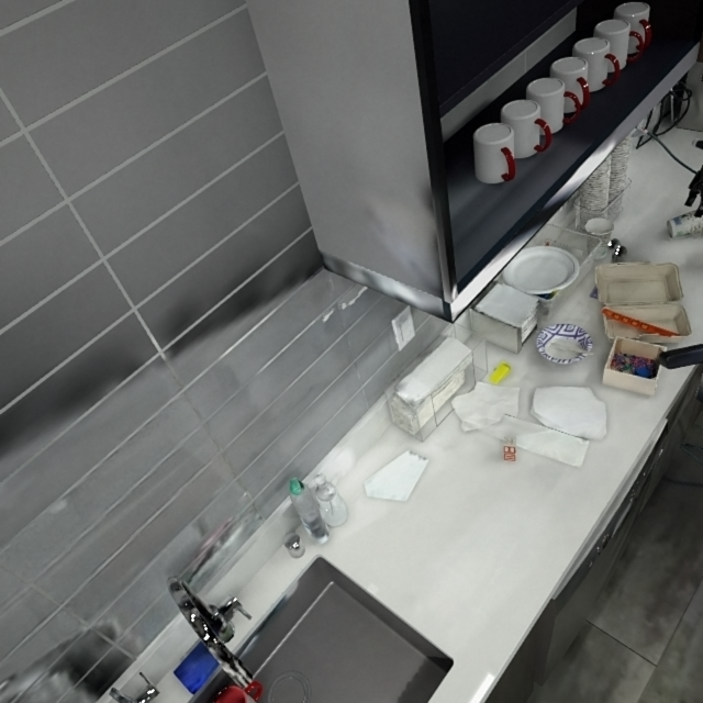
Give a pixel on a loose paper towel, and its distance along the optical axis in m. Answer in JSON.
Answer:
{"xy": [570, 400], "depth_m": 1.703}

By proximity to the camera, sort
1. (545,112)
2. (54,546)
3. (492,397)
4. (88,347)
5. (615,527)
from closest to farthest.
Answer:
1. (88,347)
2. (54,546)
3. (545,112)
4. (615,527)
5. (492,397)

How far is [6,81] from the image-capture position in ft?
2.48

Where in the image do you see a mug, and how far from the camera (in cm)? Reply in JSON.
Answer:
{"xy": [493, 167], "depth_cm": 130.5}

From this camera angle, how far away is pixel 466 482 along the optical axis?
161.7 cm

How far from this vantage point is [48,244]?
87.0 centimetres

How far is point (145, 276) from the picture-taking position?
3.307ft

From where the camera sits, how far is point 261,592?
5.002 ft

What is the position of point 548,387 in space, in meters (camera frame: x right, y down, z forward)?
(0.548, 0.099, 1.740)

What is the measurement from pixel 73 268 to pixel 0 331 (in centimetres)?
13.0

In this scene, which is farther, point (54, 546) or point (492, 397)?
point (492, 397)

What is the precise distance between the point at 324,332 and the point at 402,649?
806mm

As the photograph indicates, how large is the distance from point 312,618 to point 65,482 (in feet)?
2.77

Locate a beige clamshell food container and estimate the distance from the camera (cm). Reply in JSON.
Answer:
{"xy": [633, 280], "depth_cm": 195.9}

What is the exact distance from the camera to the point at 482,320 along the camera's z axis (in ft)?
6.12

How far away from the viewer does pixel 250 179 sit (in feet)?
3.59

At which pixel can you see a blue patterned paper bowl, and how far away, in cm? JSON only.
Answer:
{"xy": [556, 335], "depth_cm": 186.9}

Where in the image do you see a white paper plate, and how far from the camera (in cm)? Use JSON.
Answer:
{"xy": [546, 269], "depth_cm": 194.5}

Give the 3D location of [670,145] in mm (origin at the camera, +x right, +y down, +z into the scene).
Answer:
(1235, -797, 2424)

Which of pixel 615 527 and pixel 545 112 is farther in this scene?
pixel 615 527

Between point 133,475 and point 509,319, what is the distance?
1.12 metres

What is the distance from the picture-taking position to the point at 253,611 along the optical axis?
4.913 ft
